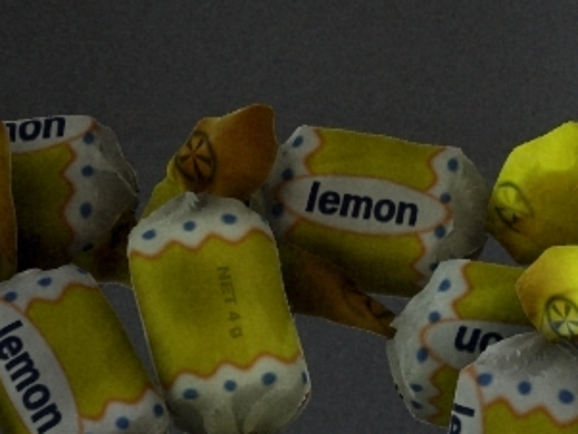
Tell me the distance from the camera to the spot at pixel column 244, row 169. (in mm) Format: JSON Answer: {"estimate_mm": 284}
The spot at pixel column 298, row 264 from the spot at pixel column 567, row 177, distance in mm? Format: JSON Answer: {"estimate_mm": 29}
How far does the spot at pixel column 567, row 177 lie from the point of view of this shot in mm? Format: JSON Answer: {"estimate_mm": 285}
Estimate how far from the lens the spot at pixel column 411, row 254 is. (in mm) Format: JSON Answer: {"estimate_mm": 287}
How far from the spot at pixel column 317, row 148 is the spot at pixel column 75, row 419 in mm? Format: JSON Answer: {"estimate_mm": 40}
